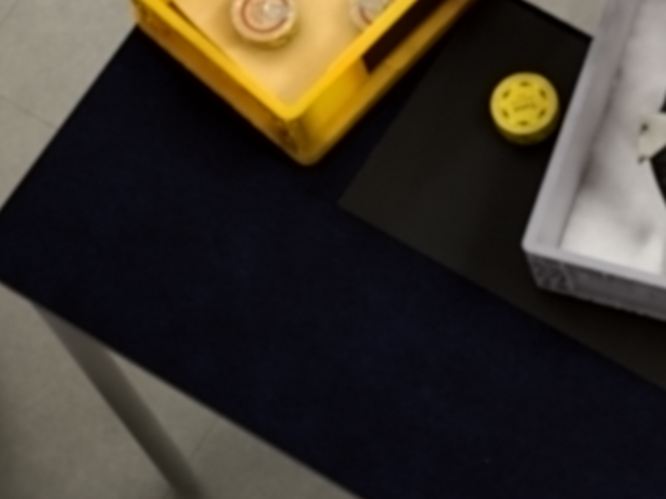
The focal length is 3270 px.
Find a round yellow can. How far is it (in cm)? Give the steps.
Location: (517, 117)
Endpoints: (514, 76), (536, 142)
Apparent size = sqrt((536 - 514)^2 + (142 - 76)^2) = 70 px
Actual size: about 7.8 cm
Distance from the camera = focal length * actual size / apparent size = 3270 * 7.8 / 70 = 364.4 cm
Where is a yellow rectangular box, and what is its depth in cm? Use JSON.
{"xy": [354, 71], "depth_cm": 360.3}
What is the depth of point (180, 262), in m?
3.615
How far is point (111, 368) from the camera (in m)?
3.929
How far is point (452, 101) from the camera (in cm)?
365.3
